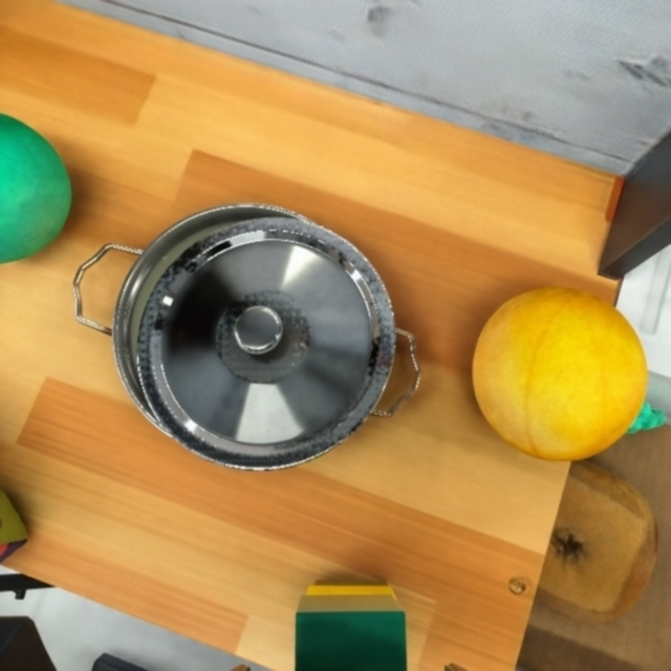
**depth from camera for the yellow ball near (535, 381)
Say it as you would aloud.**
one hundred ninety-six millimetres

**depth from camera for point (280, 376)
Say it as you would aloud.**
two hundred fourteen millimetres

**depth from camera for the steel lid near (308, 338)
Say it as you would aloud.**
two hundred seventeen millimetres

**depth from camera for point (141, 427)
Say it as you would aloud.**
two hundred forty-six millimetres

